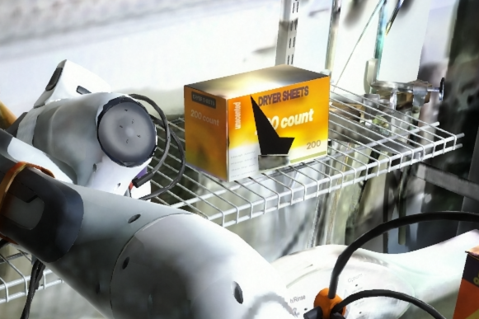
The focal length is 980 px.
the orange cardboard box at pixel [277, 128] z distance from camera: 1.38m.
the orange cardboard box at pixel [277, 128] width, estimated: 0.21m.
